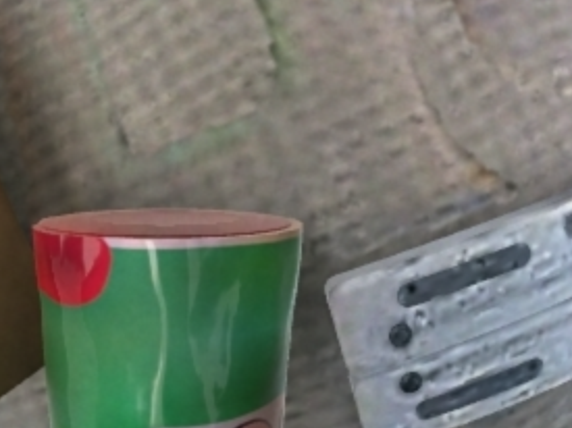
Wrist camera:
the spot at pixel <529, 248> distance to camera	16.0 cm.
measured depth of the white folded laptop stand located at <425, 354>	16.3 cm.
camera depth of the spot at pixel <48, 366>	12.1 cm.
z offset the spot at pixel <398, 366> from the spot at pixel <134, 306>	5.9 cm.
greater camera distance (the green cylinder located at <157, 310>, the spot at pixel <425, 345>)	The spot at pixel <425, 345>.
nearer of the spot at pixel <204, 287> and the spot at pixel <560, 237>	The spot at pixel <204, 287>.
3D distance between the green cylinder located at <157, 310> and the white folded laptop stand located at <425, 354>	9.6 cm.
